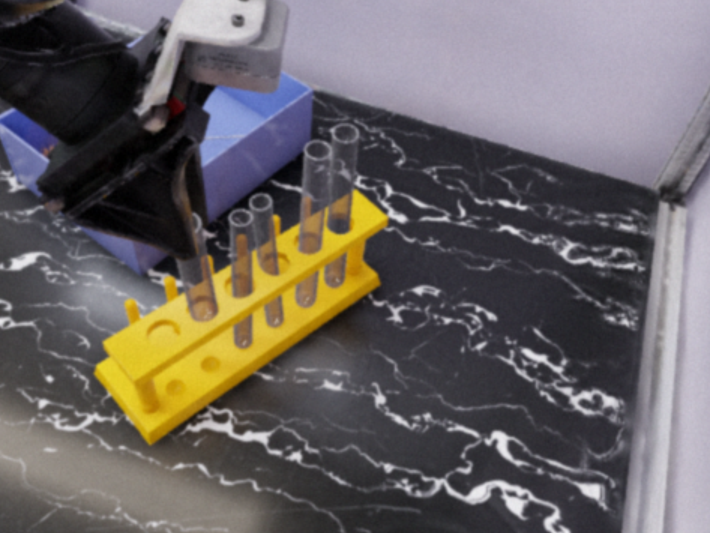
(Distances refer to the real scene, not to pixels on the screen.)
Straight-line distance, pixel (x=517, y=144) to pixel (x=39, y=249): 51.7 centimetres.
The camera depth at the clear glass tube located at (x=342, y=170) is 51.8 centimetres.
Looking through the camera, pixel (x=314, y=57) is about 86.0 centimetres away.
Measured from the camera, pixel (x=623, y=464) is 57.4 centimetres away.
In this image, the depth of pixel (x=437, y=428) is roughly 58.1 centimetres.
The nearer to the camera, of pixel (x=335, y=421) and pixel (x=517, y=144), is pixel (x=335, y=421).
The distance from the camera to pixel (x=264, y=59) is 32.1 centimetres.
The estimated depth of pixel (x=39, y=249) from the camera is 65.4 centimetres.
